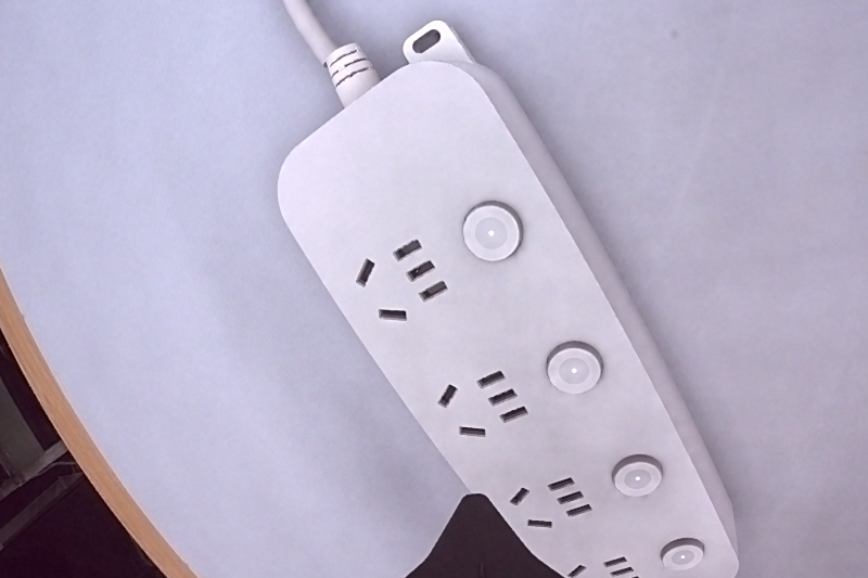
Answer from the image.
how much left or right till im lined up with the white power strip at column 499, row 240 Answer: Compared with the fingertips, the white power strip at column 499, row 240 sits off to the side by 0.6 cm right.
Let me know the depth of the white power strip at column 499, row 240. Answer: The white power strip at column 499, row 240 lies at roughly 12.4 cm from the camera.
Please report the left/right offset of the point at column 80, row 234 from the gripper. Answer: The lateral move that lines the hand up with the point at column 80, row 234 is 19.0 cm left.
